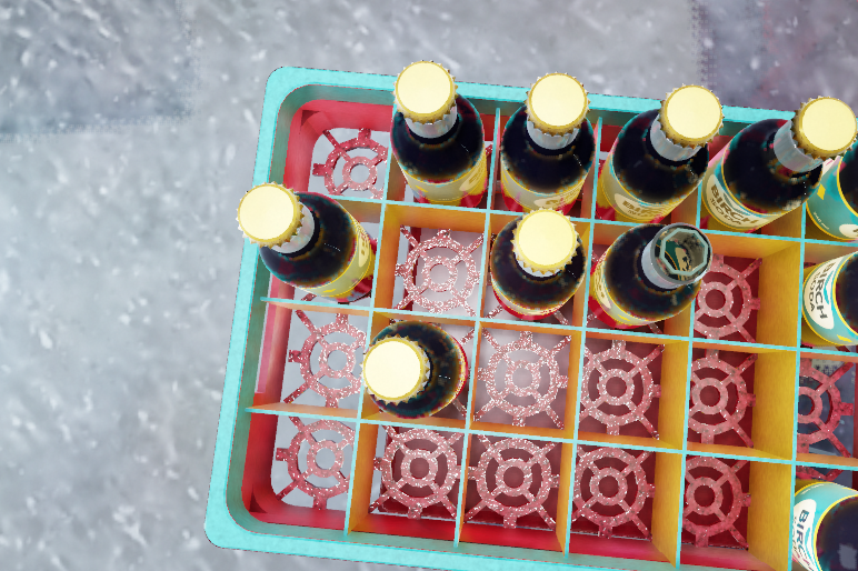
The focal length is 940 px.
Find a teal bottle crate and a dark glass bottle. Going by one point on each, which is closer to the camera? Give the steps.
Teal bottle crate: at (248, 466), depth ≈ 55.4 cm
Dark glass bottle: at (548, 256), depth ≈ 41.6 cm
Comparison: 41.6 < 55.4
Closer: dark glass bottle
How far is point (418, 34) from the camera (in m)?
1.158
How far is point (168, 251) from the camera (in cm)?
111.3
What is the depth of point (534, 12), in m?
1.162
